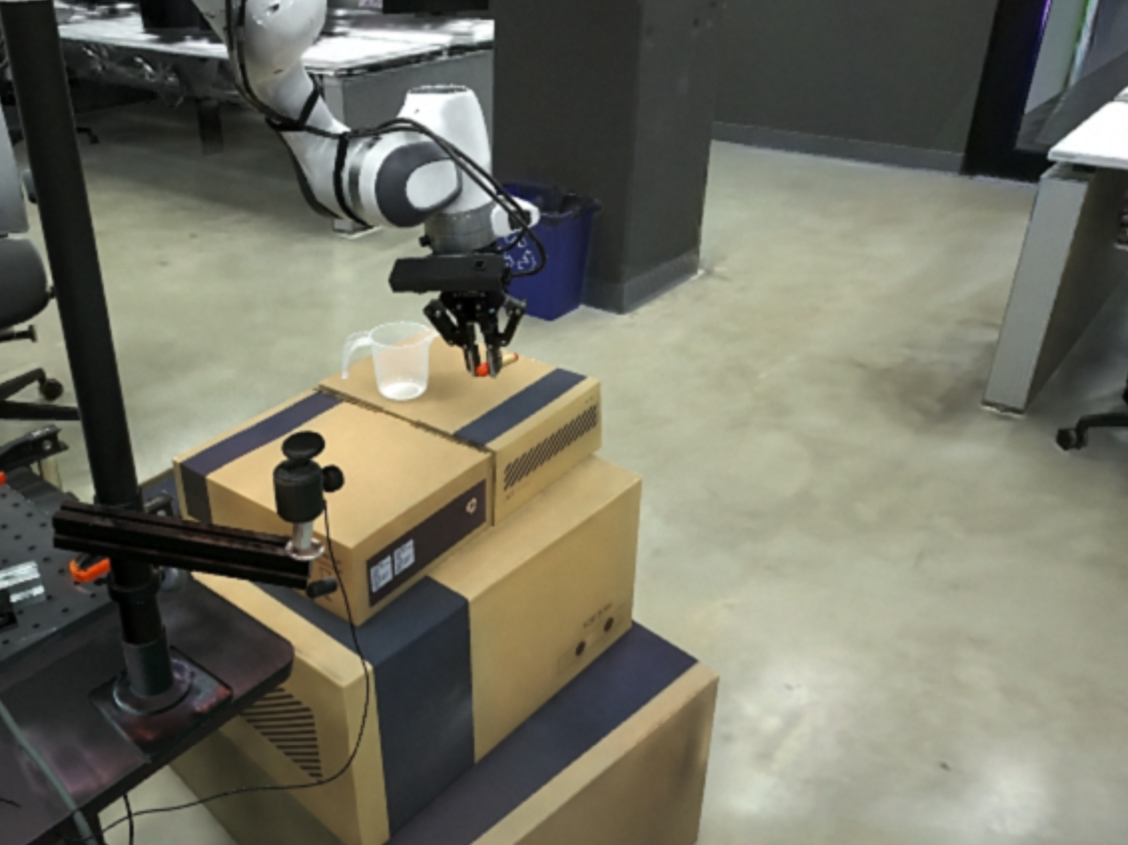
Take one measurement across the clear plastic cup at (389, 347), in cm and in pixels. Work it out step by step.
Actual size ≈ 10.0 cm
Endpoints: (378, 392), (396, 323)
Size in pixels = sqrt((396 - 378)^2 + (392 - 323)^2) = 71 px
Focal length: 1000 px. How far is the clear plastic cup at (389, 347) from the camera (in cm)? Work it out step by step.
Depth = focal length * actual size / size in pixels = 1000 * 10.0 / 71 = 140.8 cm
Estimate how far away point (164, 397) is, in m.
2.97
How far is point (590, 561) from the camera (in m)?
1.33
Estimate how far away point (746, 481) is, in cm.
248.0
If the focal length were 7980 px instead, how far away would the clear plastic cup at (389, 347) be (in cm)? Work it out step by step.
Depth = focal length * actual size / size in pixels = 7980 * 10.0 / 71 = 1123.9 cm
